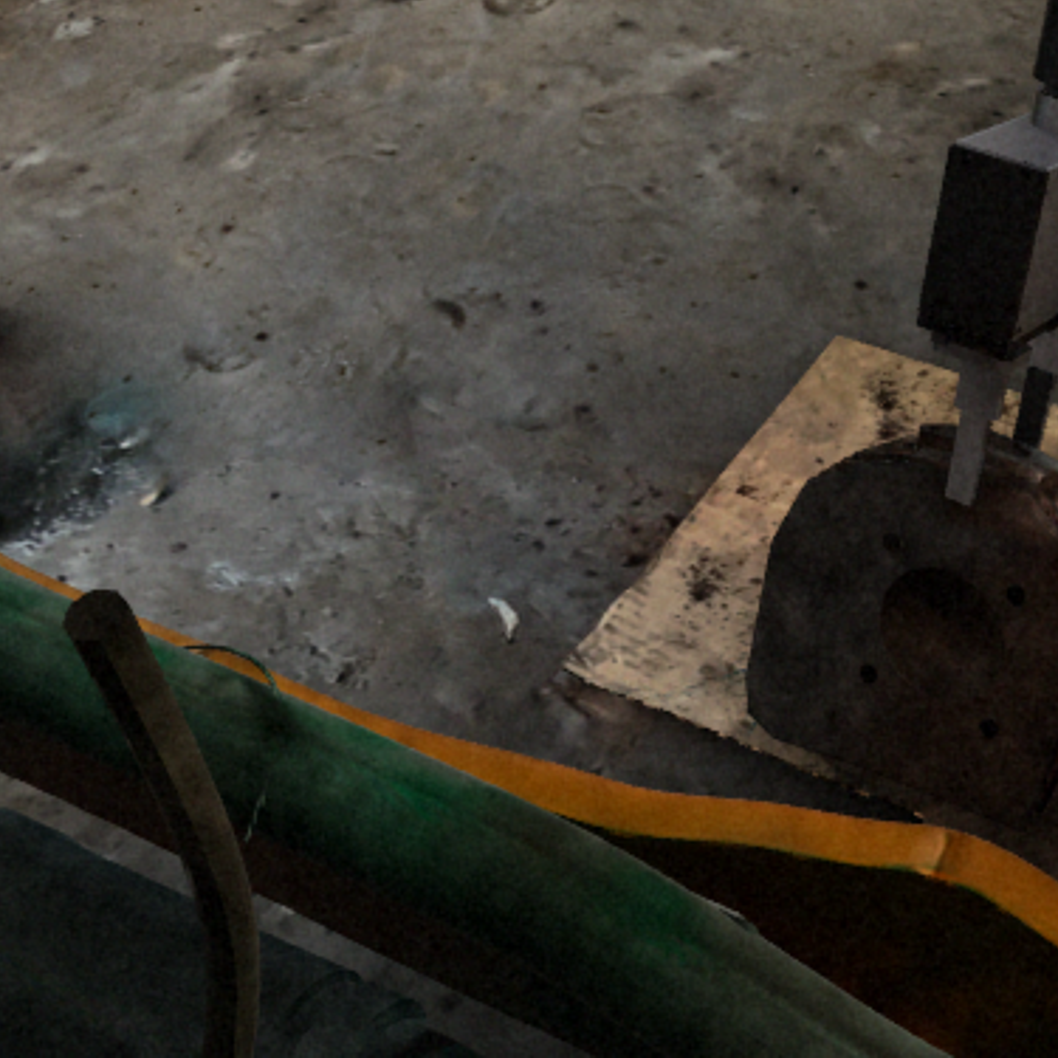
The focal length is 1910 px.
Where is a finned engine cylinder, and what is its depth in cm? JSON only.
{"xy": [980, 630], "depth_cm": 91.2}
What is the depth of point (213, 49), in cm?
154.5
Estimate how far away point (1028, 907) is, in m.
0.506
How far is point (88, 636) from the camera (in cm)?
26.3
